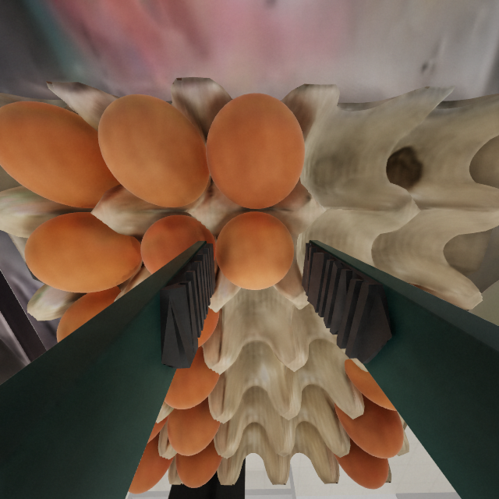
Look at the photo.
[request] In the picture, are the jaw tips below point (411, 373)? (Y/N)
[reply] N
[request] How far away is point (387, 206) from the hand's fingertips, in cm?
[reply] 7.1 cm
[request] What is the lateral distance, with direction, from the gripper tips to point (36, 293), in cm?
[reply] left: 12.1 cm
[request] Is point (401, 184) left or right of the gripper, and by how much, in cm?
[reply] right: 10.4 cm
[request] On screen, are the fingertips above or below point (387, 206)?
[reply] below
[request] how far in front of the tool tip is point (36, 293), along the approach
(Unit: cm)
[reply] 0.6 cm
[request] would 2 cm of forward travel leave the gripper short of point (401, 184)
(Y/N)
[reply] Y
